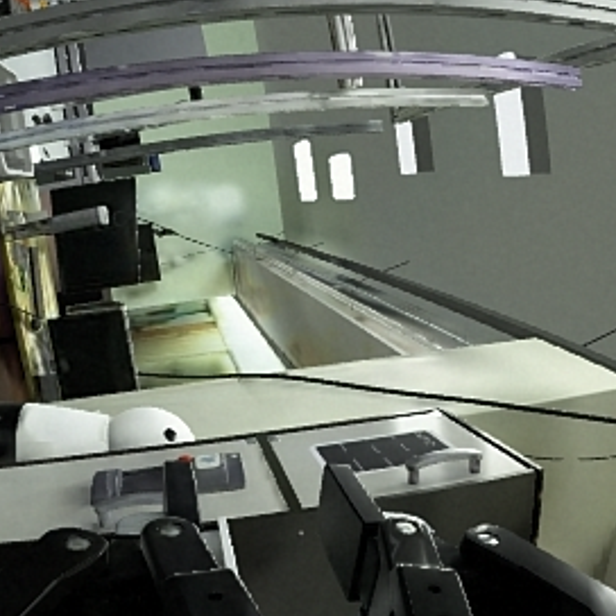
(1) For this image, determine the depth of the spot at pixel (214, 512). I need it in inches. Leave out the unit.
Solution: 24.6
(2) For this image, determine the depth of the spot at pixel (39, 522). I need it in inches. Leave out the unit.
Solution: 24.1
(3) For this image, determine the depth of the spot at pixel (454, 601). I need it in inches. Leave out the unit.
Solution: 3.6
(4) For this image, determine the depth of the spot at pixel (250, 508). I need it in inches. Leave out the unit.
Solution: 24.9
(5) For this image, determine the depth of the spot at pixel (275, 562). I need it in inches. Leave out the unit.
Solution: 23.8
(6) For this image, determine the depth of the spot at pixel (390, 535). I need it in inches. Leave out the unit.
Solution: 4.8
